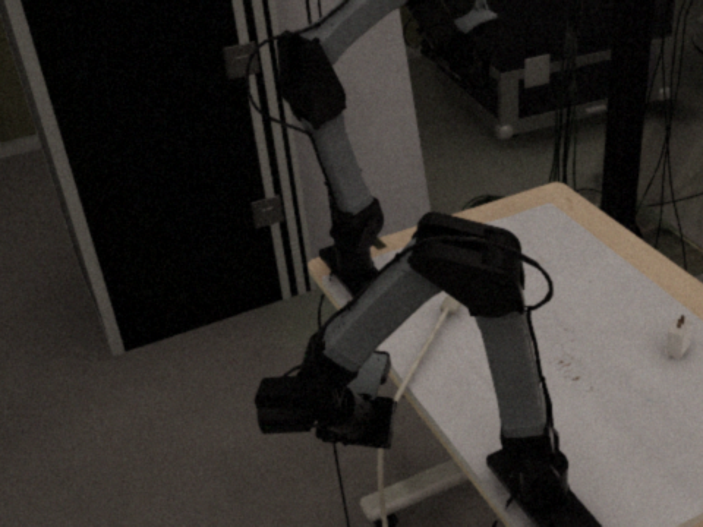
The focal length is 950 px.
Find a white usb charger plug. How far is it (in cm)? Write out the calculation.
Location: (678, 333)
Endpoints: (675, 356), (682, 315)
Span in the image = √((682 − 675)² + (356 − 315)²) = 42 px
Real span ≈ 6.9 cm
Distance = focal length × real span / span in the image = 950 × 6.9 / 42 = 156.1 cm
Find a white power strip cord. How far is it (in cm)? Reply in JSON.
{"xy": [448, 303], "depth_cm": 165.0}
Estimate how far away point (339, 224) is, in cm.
169.3
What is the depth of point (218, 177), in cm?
255.5
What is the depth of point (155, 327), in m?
2.686
